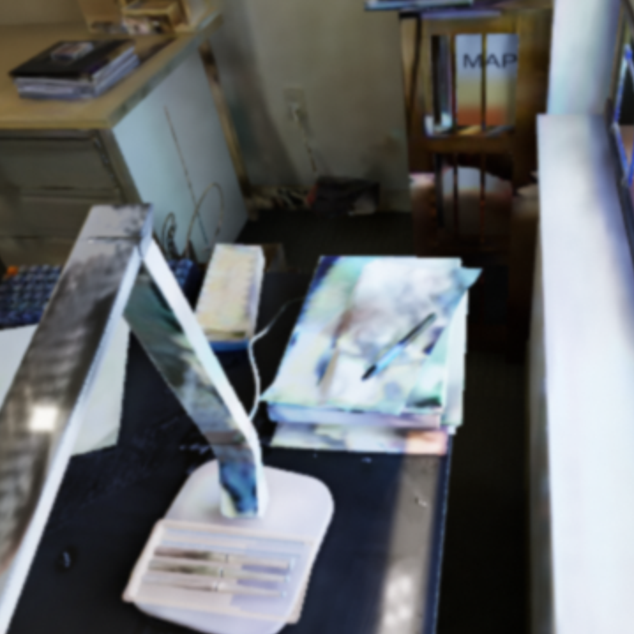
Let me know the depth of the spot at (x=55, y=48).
181.6 cm or so.
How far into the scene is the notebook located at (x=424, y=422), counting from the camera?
75.6 cm.
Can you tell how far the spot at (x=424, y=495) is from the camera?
The depth is 71.4 cm.
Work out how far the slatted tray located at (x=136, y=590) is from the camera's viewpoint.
68.2 cm or so.
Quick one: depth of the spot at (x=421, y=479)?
Depth: 72.9 cm.
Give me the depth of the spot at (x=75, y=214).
Roughly 186.4 cm.
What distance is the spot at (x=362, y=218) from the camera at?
It's 244.0 cm away.
